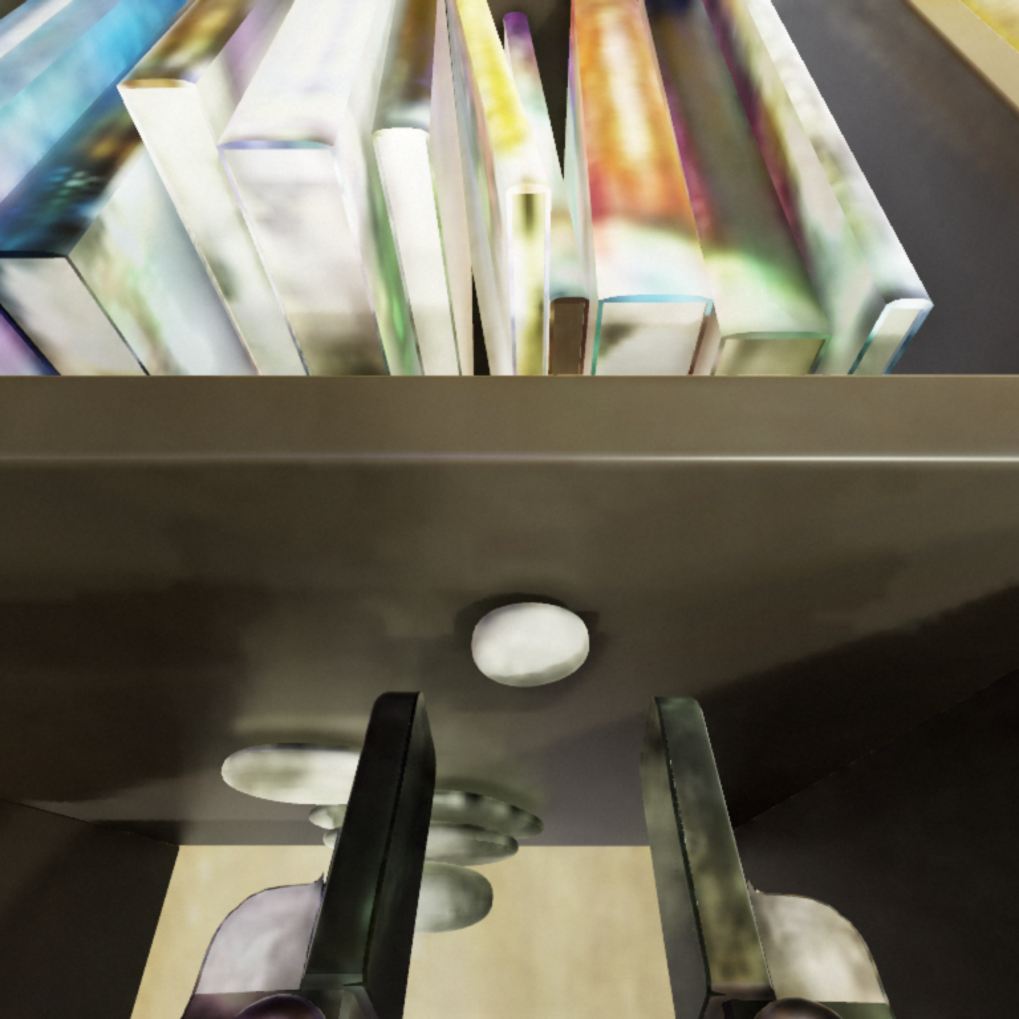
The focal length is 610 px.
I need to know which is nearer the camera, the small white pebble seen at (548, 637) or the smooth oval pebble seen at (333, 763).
The small white pebble.

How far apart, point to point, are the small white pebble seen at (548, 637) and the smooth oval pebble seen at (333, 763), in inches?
4.3 in.

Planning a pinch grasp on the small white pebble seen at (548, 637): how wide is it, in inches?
0.8 in.

